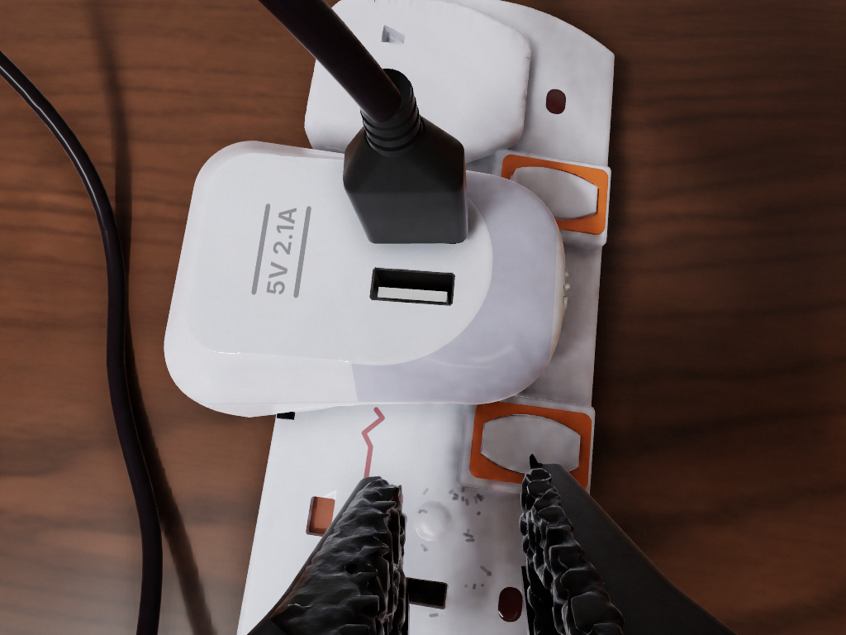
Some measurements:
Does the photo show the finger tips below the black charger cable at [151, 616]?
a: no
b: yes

a

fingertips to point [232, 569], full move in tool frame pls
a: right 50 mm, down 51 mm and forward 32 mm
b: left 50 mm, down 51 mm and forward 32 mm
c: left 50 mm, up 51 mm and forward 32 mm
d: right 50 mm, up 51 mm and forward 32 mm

b

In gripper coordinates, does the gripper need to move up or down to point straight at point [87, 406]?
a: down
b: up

a

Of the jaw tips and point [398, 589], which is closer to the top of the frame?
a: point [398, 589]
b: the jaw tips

b

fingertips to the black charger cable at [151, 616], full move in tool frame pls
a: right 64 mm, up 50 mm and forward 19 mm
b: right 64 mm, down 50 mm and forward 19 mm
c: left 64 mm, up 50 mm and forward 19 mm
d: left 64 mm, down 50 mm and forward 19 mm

d

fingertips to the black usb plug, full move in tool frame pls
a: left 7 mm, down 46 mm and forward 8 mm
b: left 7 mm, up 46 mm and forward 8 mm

b

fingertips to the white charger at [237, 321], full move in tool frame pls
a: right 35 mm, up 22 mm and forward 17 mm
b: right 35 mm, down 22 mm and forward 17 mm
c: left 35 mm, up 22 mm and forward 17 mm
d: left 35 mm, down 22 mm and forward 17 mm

c

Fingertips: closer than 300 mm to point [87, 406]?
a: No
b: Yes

b

